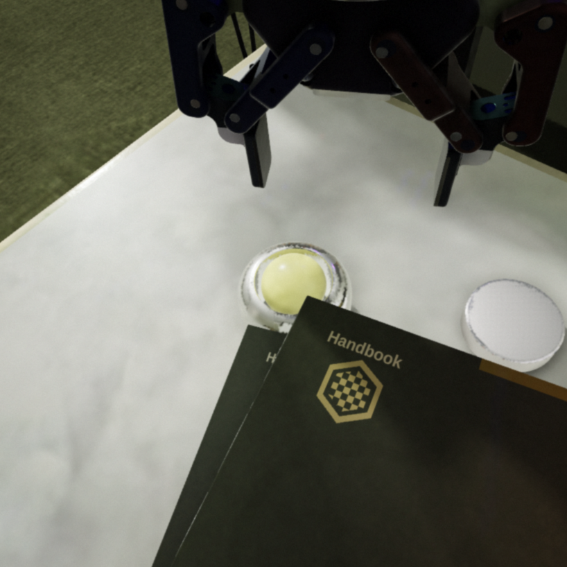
### Distance of the silver disc at (513, 323) from the lens (cm)? No need to be exact.
34 centimetres

### Distance of the spot at pixel (513, 155) from the lens (cm)? No need to be exact.
44 centimetres

### Distance of the spot at pixel (152, 357) from the lens (cm)? No need to be exact.
36 centimetres

### Distance of the spot at pixel (14, 170) from the lens (cm)? No need to be exact.
110 centimetres

### Distance of the spot at pixel (336, 117) from the lens (cm)? No need to be exact.
48 centimetres

### Distance of the spot at pixel (318, 166) from the lens (cm)? No need to be exact.
45 centimetres

